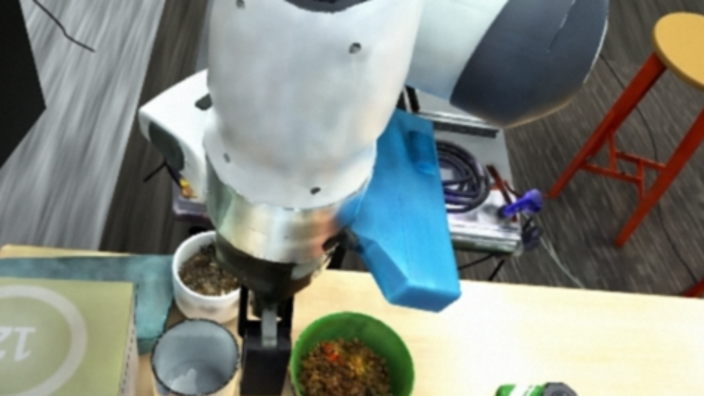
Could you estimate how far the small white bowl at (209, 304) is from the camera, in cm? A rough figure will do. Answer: Along the camera's viewing axis, the small white bowl at (209, 304) is 67 centimetres out.
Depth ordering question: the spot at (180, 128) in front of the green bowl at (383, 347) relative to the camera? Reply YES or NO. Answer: YES
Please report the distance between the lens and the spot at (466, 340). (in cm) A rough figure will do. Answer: The image puts the spot at (466, 340) at a depth of 75 centimetres.
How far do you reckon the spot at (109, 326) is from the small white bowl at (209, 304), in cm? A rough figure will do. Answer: In the real scene, the spot at (109, 326) and the small white bowl at (209, 304) are separated by 15 centimetres, point to point.
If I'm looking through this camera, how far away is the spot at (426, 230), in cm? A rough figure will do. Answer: The distance between the lens and the spot at (426, 230) is 39 centimetres.
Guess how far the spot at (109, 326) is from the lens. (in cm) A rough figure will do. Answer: The distance from the camera to the spot at (109, 326) is 52 centimetres.
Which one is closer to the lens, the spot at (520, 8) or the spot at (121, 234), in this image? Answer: Between the spot at (121, 234) and the spot at (520, 8), the nearer to the camera turns out to be the spot at (520, 8).
